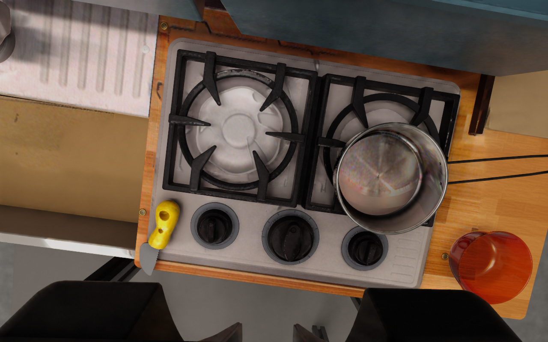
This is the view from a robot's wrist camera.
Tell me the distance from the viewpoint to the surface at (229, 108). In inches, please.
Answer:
11.2
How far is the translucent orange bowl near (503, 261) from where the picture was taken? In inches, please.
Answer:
12.2
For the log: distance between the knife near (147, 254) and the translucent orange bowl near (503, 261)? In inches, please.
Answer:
15.1
